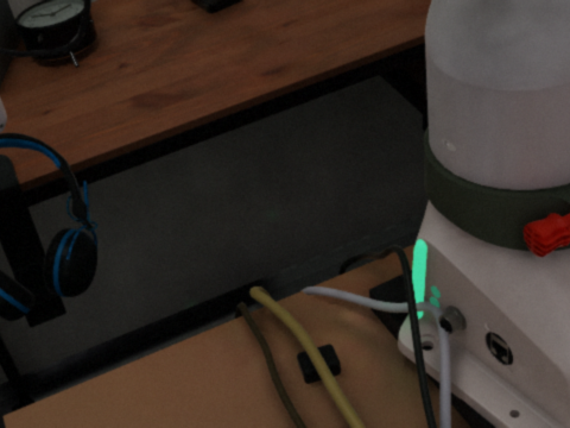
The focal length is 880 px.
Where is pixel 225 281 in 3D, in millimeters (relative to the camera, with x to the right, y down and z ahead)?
(-113, 126, 1661)

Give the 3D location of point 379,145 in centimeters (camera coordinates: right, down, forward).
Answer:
(17.3, -12.5, 162.4)

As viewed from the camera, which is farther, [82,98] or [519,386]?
[82,98]

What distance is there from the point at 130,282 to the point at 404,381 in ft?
3.348

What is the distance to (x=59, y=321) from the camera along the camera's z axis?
1554 mm

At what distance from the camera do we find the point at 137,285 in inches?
62.18

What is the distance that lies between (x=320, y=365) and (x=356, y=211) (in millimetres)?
1111

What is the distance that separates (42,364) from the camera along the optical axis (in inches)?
62.75

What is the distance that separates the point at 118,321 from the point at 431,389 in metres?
1.087

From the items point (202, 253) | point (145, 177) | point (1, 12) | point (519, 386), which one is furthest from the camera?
point (202, 253)

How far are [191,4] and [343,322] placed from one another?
634 millimetres

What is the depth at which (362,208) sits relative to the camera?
1.700 metres

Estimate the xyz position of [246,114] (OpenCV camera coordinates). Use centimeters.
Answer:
(-4.3, -11.0, 98.1)

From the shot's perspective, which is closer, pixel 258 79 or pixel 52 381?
pixel 258 79

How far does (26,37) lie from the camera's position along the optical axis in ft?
3.503

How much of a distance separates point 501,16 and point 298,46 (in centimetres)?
58.5

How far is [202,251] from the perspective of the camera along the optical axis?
1.596 m

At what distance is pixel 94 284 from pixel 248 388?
96.3 cm

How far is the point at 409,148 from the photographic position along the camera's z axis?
165.8 centimetres

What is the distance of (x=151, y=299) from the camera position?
1.611 m

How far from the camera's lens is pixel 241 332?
0.669 metres

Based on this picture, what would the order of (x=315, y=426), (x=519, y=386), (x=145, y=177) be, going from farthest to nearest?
(x=145, y=177) → (x=315, y=426) → (x=519, y=386)

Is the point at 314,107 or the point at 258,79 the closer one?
the point at 258,79
